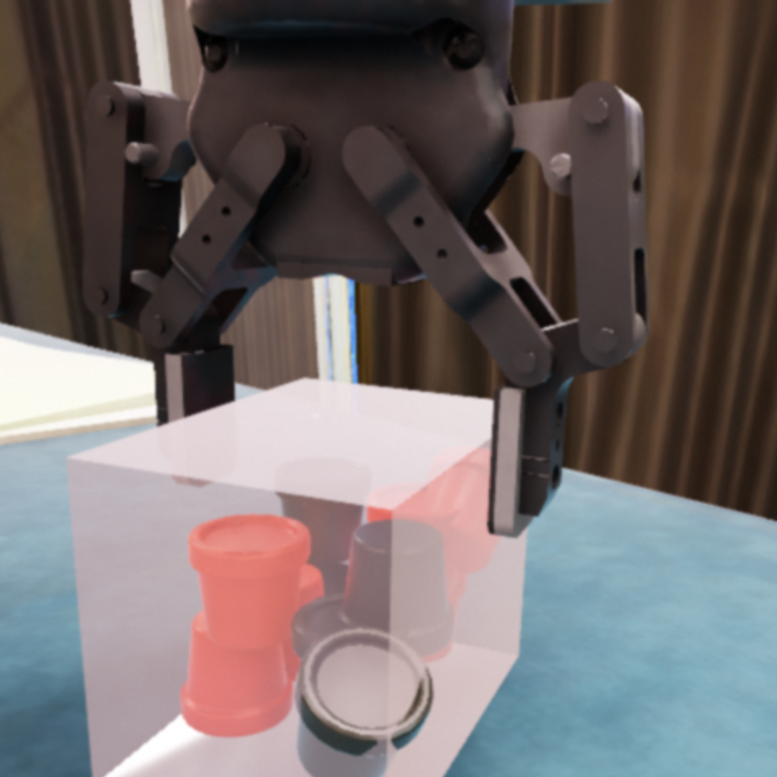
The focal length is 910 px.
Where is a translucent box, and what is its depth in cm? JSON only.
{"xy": [266, 654], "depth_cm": 19.5}
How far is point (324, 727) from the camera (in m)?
0.191
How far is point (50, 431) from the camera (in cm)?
52.9
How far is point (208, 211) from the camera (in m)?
0.219
